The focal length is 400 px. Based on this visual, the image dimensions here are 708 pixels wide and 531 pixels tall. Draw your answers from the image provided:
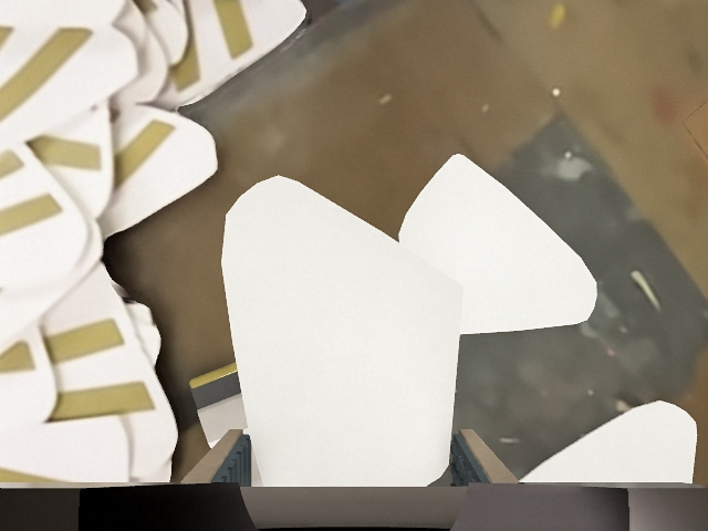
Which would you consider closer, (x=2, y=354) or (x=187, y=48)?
(x=2, y=354)

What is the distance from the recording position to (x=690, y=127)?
0.20 metres

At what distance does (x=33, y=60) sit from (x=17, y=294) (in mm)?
112

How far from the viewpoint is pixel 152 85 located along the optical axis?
20.3 cm

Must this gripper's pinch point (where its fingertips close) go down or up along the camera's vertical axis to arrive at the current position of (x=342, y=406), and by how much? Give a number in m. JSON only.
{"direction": "up", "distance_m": 0.018}

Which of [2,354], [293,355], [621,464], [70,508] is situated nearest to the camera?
[70,508]

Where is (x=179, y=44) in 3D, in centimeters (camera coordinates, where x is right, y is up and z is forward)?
(-8.9, 11.3, 20.5)

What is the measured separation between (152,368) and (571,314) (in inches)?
8.00

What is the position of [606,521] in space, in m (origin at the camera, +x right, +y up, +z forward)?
(0.009, -0.009, 0.015)

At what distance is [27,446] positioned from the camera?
0.17 metres

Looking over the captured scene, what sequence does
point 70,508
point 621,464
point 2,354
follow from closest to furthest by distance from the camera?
point 70,508
point 2,354
point 621,464

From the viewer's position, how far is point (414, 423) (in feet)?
0.39

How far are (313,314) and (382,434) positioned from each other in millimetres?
41

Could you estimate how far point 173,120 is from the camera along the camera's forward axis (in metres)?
0.20

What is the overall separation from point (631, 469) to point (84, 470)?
9.99 inches

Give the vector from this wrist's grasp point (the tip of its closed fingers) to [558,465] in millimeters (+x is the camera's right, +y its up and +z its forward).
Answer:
(99, -36, 66)

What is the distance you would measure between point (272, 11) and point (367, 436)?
0.21 m

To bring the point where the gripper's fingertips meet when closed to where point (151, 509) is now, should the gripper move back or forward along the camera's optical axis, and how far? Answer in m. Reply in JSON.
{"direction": "back", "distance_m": 0.112}

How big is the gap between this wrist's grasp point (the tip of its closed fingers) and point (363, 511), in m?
0.12

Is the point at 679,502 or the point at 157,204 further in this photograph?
the point at 157,204

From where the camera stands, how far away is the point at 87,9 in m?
0.20

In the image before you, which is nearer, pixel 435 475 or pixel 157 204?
pixel 435 475

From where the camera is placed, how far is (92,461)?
17.9cm

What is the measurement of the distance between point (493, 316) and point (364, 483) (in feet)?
0.36

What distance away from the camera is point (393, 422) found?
0.12 metres

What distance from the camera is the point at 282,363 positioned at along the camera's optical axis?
0.12 m

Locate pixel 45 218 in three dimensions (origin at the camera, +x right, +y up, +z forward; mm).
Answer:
(-142, 22, 185)
